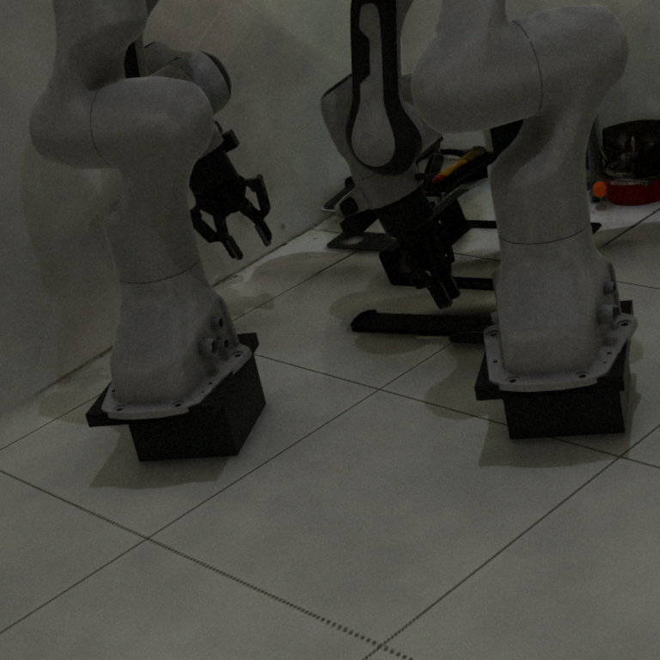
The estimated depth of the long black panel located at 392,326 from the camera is 215 centimeters.
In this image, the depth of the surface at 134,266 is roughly 180 centimeters.
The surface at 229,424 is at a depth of 186 centimeters.
